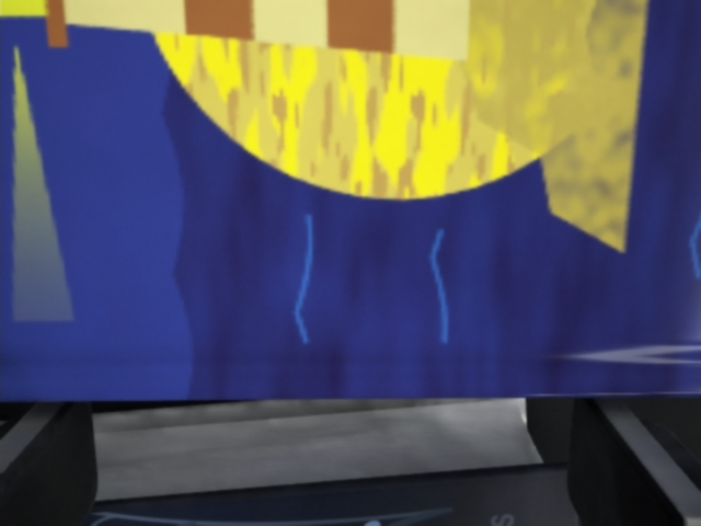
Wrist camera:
- point [349, 477] left/right from fingers: Right by 0.3 centimeters.
- point [255, 480] horizontal side vs hand: Left.
- jaw alignment to point [338, 406]: Right by 0.0 centimeters / down by 2.3 centimeters.
- wrist-cam vertical offset from the gripper's centerline to point [255, 480]: Down by 3.1 centimeters.
- forward fingertip travel left to point [338, 406]: 4.3 centimeters.
- point [349, 477] up/down from approach axis (gripper frame): Down by 2.9 centimeters.
- range to point [255, 480]: 16.0 centimeters.
